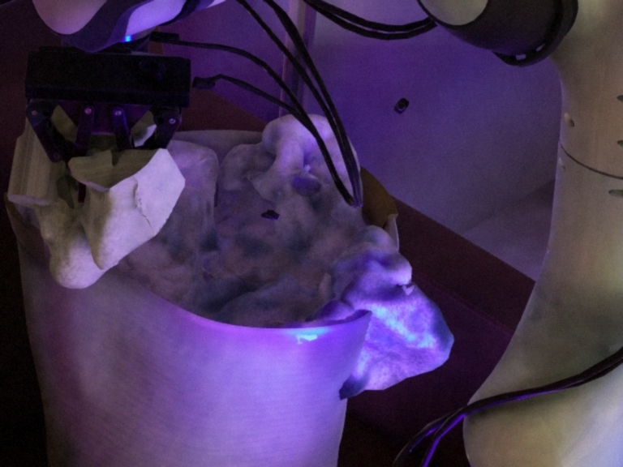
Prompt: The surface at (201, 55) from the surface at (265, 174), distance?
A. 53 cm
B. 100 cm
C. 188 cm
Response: A.

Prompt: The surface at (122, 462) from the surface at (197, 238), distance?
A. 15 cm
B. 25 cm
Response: B.

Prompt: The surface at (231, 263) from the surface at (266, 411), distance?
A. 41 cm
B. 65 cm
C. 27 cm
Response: C.

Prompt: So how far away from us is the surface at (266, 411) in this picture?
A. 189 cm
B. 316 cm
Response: A.

